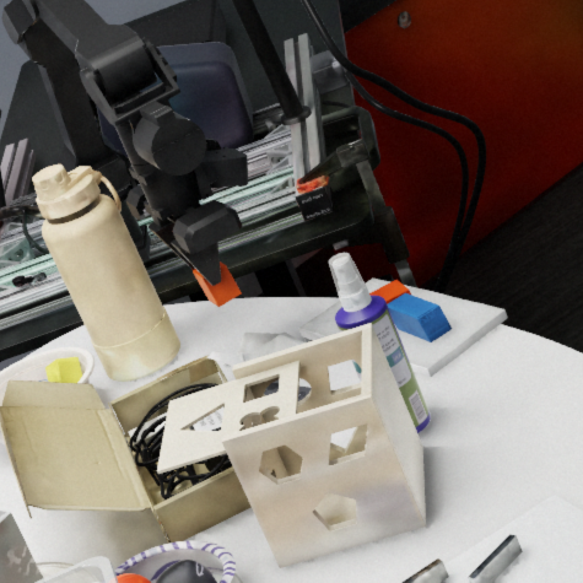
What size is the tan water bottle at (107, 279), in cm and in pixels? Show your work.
Real size: about 21.0 cm
Opposite edges: (76, 212), (151, 374)
Size in the image = sqrt((151 - 76)^2 + (374 - 212)^2) = 179 px
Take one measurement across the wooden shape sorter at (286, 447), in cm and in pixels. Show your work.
Real size: about 19.8 cm
Opposite edges: (258, 357), (320, 557)
Size in the image = sqrt((320 - 258)^2 + (557 - 357)^2) = 209 px
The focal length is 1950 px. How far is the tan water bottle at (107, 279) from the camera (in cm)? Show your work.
Distance from the camera = focal length * real size / size in the image = 1950 * 21.0 / 179 = 228.8 cm
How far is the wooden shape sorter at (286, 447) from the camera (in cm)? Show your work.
Distance from the camera = focal length * real size / size in the image = 1950 * 19.8 / 209 = 184.7 cm
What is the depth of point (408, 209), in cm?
387.5
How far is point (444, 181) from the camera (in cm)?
392.1
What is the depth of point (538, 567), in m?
1.625
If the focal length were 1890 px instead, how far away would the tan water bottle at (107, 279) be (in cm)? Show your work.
Distance from the camera = focal length * real size / size in the image = 1890 * 21.0 / 179 = 221.7 cm
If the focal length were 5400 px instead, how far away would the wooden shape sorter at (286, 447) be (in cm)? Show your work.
Distance from the camera = focal length * real size / size in the image = 5400 * 19.8 / 209 = 511.6 cm
